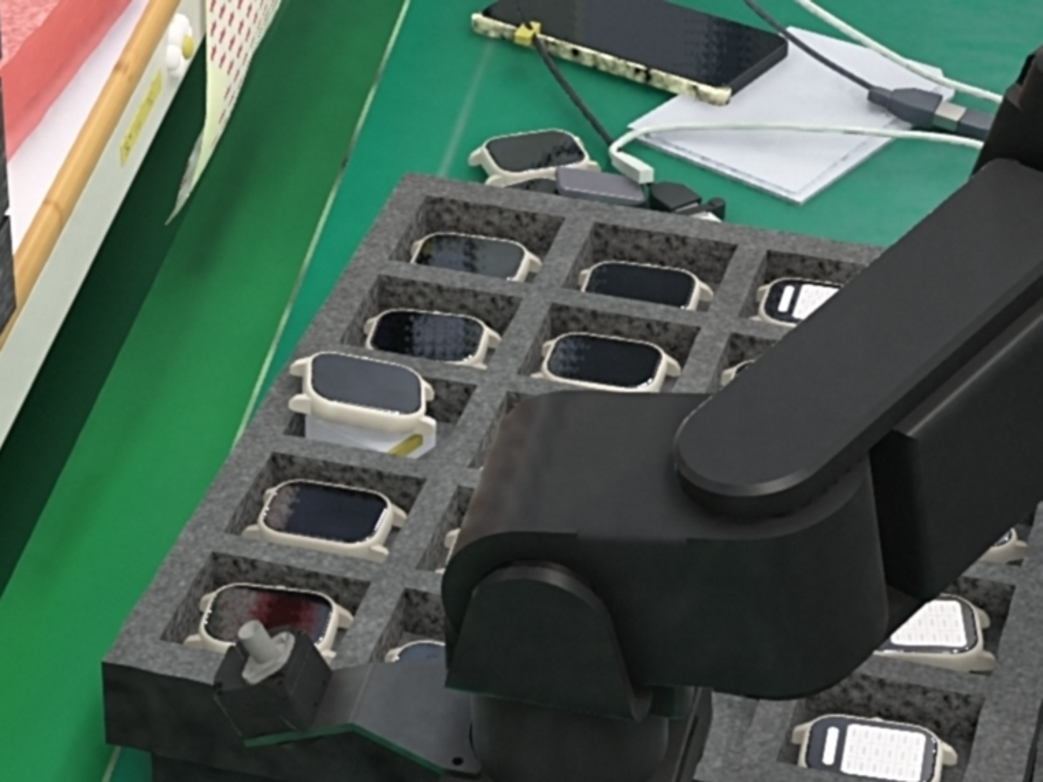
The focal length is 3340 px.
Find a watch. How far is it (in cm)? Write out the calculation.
Location: (368, 400)
Edges: (302, 381), (425, 404)
Apparent size = √((425 - 302)² + (404 - 381)²) = 125 px
Physical size ≈ 4.8 cm
Depth = focal length · physical size / apparent size = 3340 · 4.8 / 125 = 128.3 cm
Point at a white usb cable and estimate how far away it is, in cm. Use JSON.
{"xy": [626, 166], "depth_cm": 154.7}
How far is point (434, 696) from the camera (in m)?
0.98
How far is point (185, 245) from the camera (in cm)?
152.5
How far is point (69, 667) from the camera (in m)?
1.28
